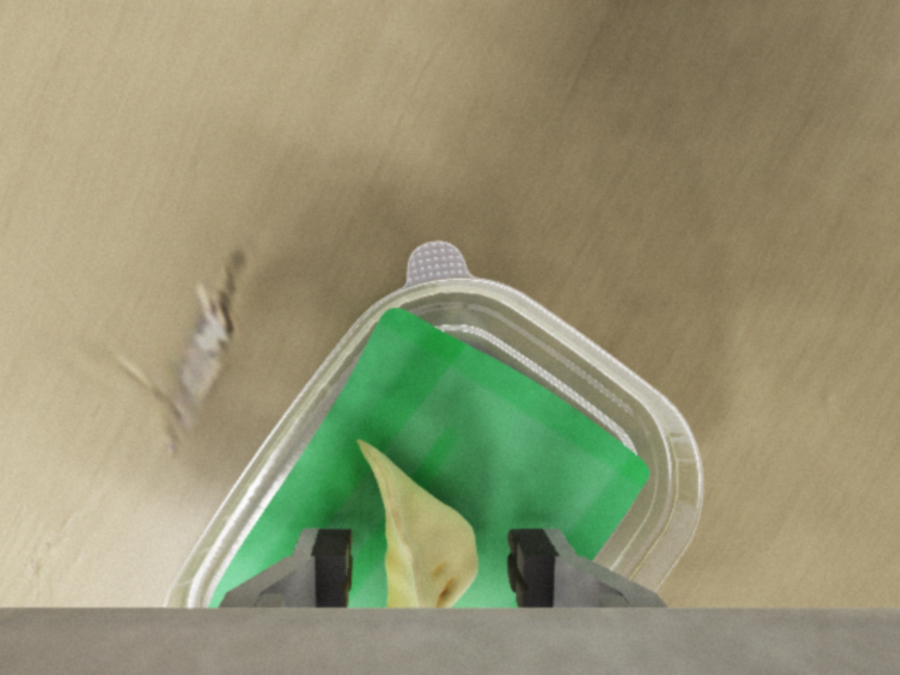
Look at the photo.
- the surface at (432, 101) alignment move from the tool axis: 0.0 in to the right; 5.4 in up
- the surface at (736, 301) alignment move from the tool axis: 3.8 in to the right; 3.0 in up
